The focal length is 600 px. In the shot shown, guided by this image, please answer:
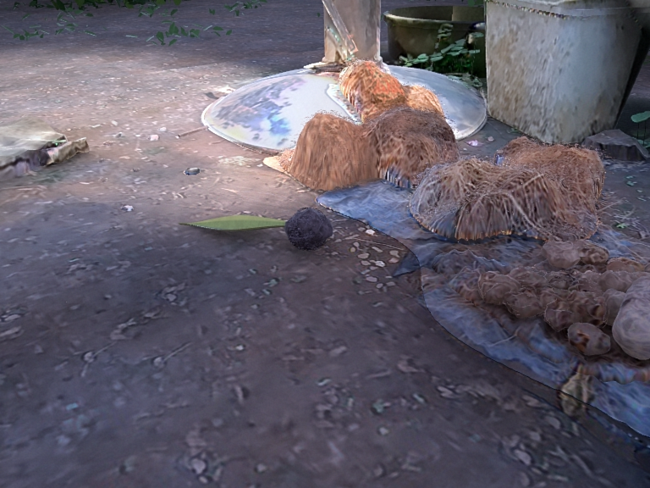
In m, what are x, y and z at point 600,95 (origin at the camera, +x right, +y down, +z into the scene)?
(0.438, -0.236, 0.962)

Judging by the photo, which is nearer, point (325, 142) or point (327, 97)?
point (325, 142)

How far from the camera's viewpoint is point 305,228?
66.3 cm

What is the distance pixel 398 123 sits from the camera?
831 millimetres

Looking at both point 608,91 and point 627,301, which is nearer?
point 627,301

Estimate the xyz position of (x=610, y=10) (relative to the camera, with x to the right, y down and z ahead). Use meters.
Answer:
(0.411, -0.335, 0.870)

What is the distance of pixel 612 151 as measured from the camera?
92.9cm

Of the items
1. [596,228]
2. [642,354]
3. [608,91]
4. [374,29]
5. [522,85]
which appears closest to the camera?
[642,354]

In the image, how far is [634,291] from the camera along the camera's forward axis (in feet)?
1.71

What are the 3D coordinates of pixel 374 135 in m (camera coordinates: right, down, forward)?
(0.069, -0.150, 0.838)

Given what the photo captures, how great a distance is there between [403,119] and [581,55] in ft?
1.01

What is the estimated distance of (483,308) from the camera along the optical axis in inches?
22.47

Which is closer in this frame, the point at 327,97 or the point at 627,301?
the point at 627,301

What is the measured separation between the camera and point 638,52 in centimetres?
93.5

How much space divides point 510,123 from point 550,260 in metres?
0.53

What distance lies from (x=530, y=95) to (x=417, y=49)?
18.03 inches

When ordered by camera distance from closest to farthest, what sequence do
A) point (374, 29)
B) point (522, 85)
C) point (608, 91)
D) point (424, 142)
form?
point (424, 142), point (608, 91), point (522, 85), point (374, 29)

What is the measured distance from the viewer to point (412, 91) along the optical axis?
38.16 inches

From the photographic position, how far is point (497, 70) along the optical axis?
1.09m

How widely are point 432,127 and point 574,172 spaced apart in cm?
20.4

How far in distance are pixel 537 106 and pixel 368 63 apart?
28.9 cm

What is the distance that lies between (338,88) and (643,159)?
19.55 inches

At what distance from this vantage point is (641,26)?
909 mm
